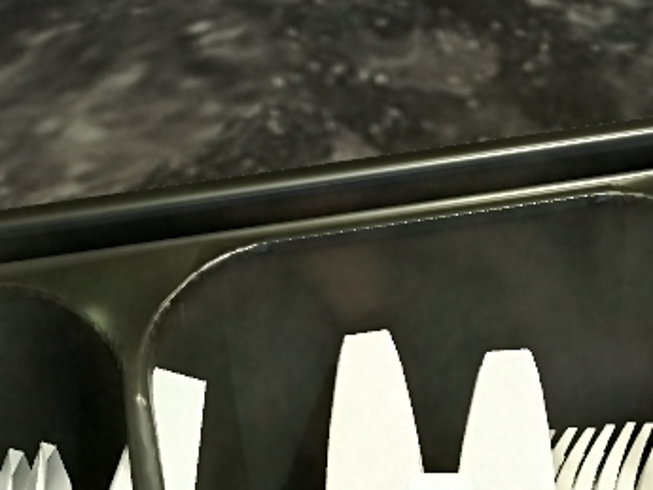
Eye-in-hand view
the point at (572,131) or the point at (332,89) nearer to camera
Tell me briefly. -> The point at (572,131) sits closer.
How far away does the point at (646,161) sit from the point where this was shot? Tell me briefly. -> Roughly 23.7cm.
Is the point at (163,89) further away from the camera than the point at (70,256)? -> Yes.
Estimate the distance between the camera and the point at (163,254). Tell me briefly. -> The camera is 23.2cm from the point at (163,254).
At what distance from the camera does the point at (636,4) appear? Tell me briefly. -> About 36.0cm from the camera.
